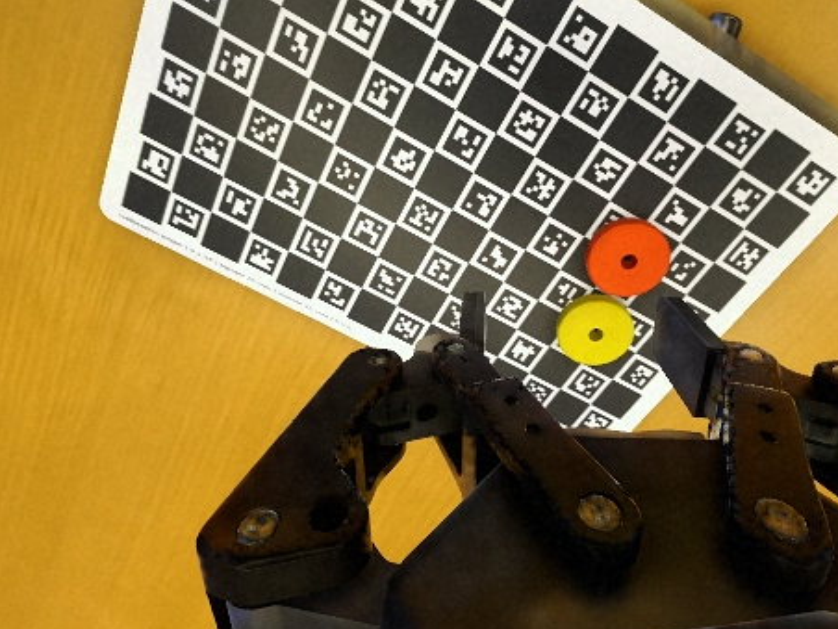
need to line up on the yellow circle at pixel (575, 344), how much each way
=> Right 18mm / down 47mm.
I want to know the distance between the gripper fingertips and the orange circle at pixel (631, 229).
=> 69mm.
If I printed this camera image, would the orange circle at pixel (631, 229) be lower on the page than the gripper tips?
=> No.
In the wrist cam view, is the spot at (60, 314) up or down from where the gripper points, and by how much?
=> Down 44mm.
